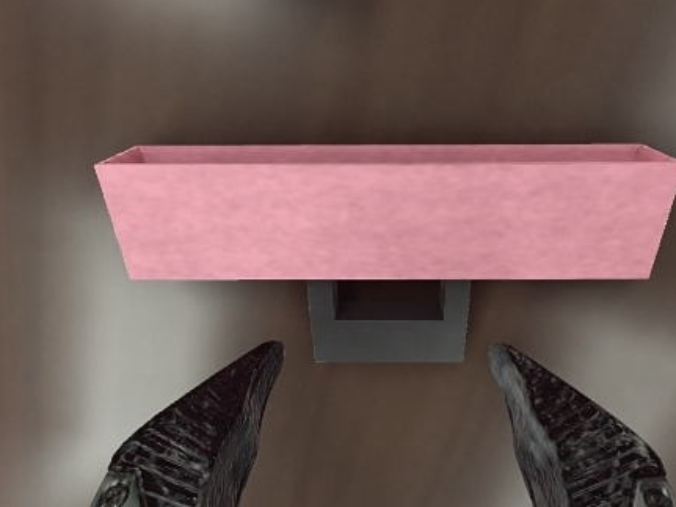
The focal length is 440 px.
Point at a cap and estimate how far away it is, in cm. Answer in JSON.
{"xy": [372, 206], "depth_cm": 12.0}
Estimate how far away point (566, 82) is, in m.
0.13
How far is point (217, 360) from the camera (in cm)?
16.6
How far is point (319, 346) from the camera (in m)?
0.15
